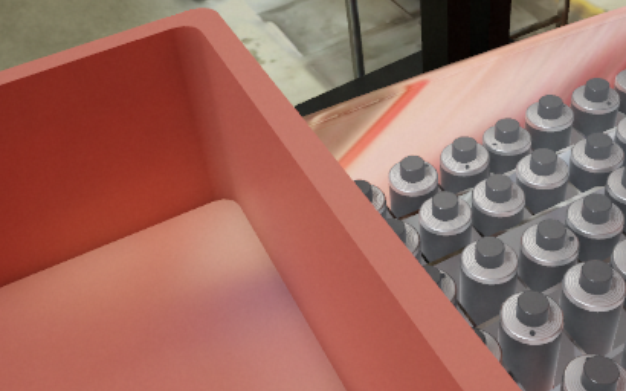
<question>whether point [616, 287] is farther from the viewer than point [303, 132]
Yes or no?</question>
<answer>Yes</answer>
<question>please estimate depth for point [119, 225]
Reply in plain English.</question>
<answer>I'd say 399 millimetres.</answer>
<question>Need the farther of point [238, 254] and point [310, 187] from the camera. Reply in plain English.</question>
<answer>Probably point [238, 254].</answer>
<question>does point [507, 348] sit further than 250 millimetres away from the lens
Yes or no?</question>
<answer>Yes</answer>
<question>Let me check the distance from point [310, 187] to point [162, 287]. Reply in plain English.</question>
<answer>About 151 millimetres apart.</answer>
